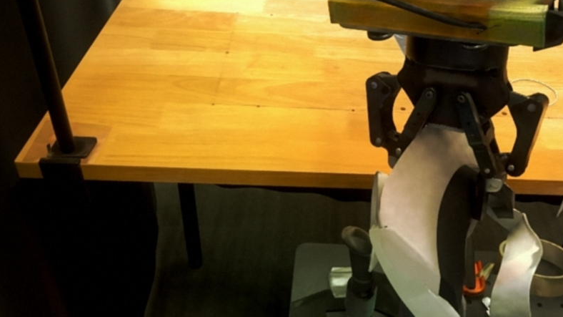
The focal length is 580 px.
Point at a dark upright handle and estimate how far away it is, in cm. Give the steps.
Pixel: (356, 237)
Edge pixels: (356, 226), (367, 295)
Size in pixels = sqrt((367 - 356)^2 + (295 - 226)^2) = 70 px
Actual size: about 7.4 cm
Depth = focal length * actual size / size in pixels = 580 * 7.4 / 70 = 61.3 cm
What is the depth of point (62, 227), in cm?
97.4
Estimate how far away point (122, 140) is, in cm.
79.9
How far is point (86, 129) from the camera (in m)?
0.81
